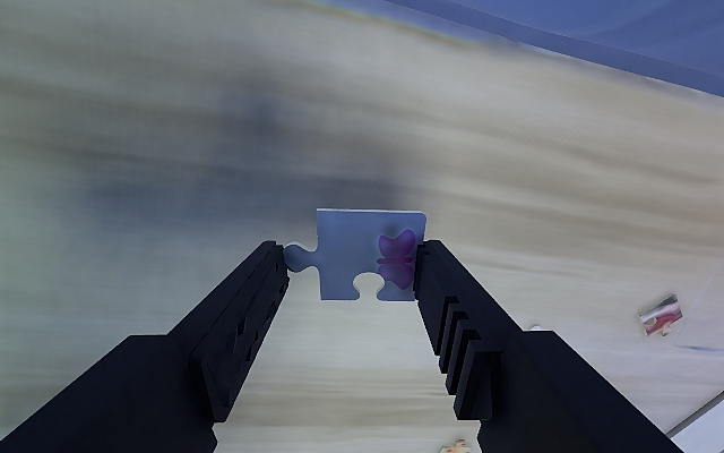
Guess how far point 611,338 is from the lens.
184 millimeters
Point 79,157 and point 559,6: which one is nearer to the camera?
point 559,6
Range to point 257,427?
174 millimeters
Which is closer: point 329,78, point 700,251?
point 329,78
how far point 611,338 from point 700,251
86 millimeters
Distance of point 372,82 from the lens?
109 millimeters
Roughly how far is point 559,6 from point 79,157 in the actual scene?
197 millimeters
